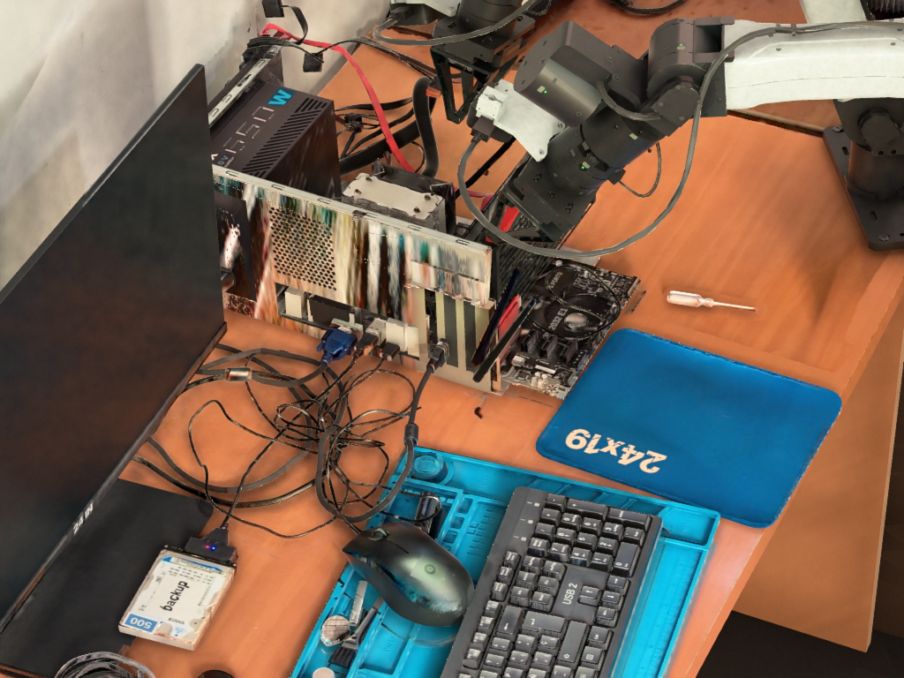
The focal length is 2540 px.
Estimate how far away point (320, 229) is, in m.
2.515
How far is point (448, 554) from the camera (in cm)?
221.0
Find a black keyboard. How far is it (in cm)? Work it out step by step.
Pixel: (592, 575)
Edge pixels: (481, 574), (630, 623)
Span in pixels = sqrt((630 - 481)**2 + (623 - 574)**2) = 157 px
Actual span ~ 13.8 cm
Depth = focal length * actual span / span in pixels = 2540 * 13.8 / 157 = 223.3 cm
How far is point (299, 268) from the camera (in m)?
2.444
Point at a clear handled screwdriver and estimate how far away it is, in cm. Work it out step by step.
Pixel: (697, 302)
Edge pixels: (667, 296), (756, 309)
Span in pixels = sqrt((756 - 667)**2 + (309 - 296)**2) = 90 px
Actual span ~ 8.8 cm
Depth = focal length * actual span / span in pixels = 2540 * 8.8 / 90 = 248.4 cm
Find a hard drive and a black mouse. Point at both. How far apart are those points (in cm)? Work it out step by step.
Hard drive: pixel (166, 596), depth ~ 222.5 cm
Black mouse: pixel (421, 594), depth ~ 218.0 cm
Gap across the image ~ 22.4 cm
Depth gap = 222.5 - 218.0 = 4.5 cm
Distance = sqrt(gap across the image**2 + depth gap**2) = sqrt(22.4**2 + 4.5**2) = 22.8 cm
